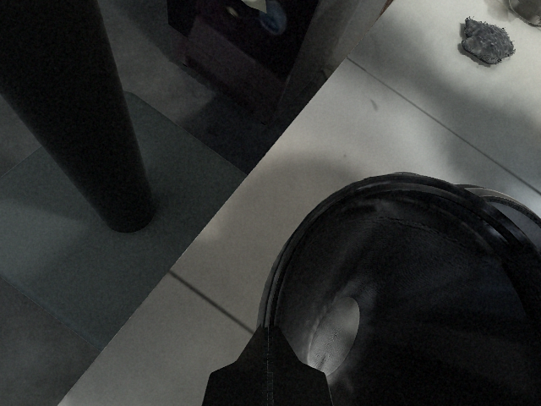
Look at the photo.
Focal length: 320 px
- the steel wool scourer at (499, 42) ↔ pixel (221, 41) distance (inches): 33.9
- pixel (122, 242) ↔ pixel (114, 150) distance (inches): 15.3
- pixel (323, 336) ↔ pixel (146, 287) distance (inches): 26.3
